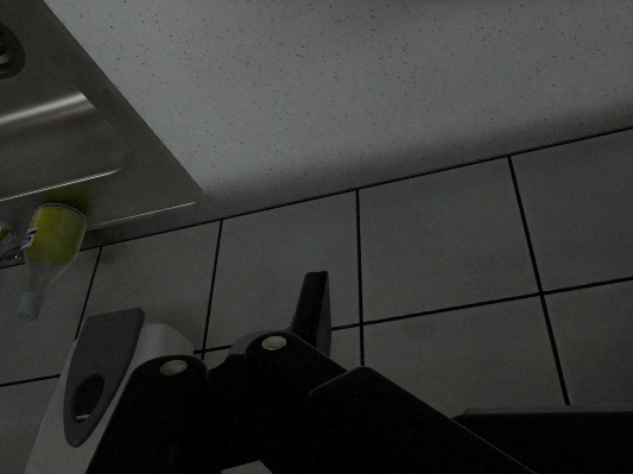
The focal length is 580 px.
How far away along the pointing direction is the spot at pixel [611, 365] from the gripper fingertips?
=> 31.2 cm.
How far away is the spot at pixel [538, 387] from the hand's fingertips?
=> 42.9 cm.
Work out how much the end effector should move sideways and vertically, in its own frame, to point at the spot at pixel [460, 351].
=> 6.1 cm right, 25.6 cm down.
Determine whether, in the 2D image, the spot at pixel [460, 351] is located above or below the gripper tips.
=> Below.
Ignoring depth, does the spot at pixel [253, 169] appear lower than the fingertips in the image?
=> No.
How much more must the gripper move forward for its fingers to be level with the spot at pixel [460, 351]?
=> 36.2 cm.
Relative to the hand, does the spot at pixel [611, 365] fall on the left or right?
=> Right.
